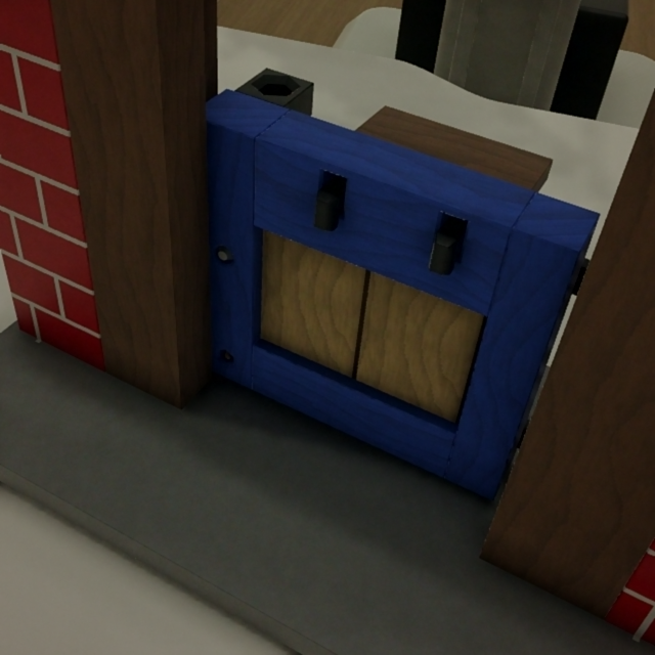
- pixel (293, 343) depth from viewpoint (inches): 8.9
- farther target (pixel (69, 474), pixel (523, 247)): pixel (69, 474)
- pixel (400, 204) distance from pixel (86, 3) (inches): 2.9
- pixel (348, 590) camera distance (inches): 7.8
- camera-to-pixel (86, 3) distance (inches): 6.5
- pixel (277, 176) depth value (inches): 7.4
